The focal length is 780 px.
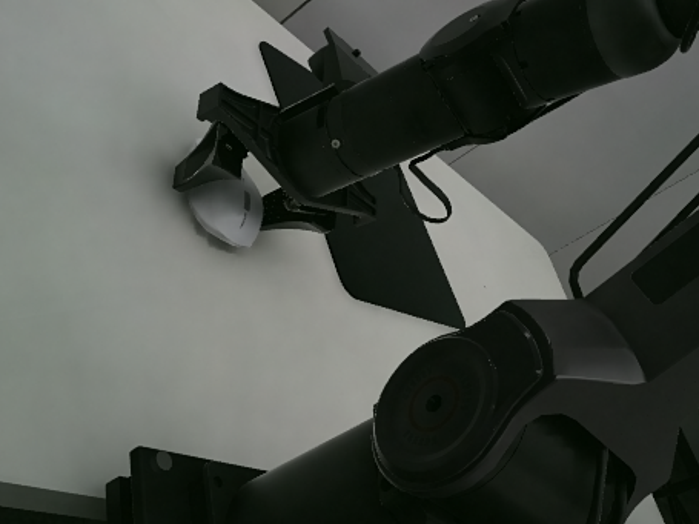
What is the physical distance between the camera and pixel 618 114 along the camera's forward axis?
123.2cm

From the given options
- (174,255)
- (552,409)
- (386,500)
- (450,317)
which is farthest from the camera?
(450,317)

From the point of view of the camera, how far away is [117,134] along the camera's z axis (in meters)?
0.537

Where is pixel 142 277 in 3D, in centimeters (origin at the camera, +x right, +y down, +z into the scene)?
(-12.8, 0.9, 48.1)

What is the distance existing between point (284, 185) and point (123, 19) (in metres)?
0.227

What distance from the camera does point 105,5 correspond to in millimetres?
611

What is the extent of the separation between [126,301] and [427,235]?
518mm

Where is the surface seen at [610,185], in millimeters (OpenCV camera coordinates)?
(467, -137, 1384)

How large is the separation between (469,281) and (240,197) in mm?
473

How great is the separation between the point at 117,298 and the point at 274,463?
14.2cm

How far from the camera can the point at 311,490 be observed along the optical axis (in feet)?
1.019

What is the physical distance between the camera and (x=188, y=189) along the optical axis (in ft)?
1.812

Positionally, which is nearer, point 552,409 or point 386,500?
point 552,409

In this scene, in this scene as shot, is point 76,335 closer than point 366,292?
Yes

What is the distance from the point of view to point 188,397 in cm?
45.9

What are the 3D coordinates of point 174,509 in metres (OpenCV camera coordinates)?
(-0.076, 0.108, 0.340)

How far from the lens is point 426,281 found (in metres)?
0.843

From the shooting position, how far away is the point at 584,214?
144.2 centimetres

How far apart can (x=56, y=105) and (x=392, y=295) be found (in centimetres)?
36.8

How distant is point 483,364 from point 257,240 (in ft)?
1.208

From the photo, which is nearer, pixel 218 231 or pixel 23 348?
pixel 23 348

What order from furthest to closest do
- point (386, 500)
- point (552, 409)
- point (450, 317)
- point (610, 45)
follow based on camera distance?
point (450, 317) → point (610, 45) → point (386, 500) → point (552, 409)

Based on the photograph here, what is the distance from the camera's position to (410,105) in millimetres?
456
